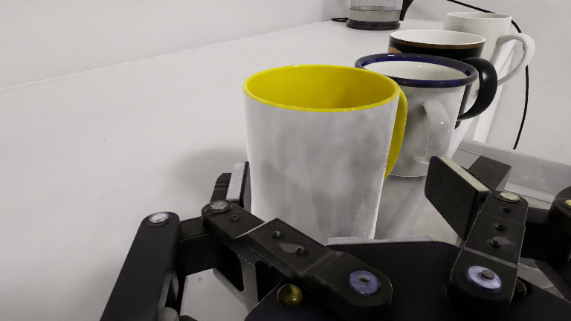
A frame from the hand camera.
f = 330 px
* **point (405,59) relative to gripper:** 90 mm to the right; 35 mm up; 156 mm forward
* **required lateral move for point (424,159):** right
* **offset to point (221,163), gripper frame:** 77 mm to the left; 49 mm down; 118 mm forward
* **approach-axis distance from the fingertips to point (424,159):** 55 mm
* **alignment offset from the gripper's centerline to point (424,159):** 74 mm to the right; 21 mm down
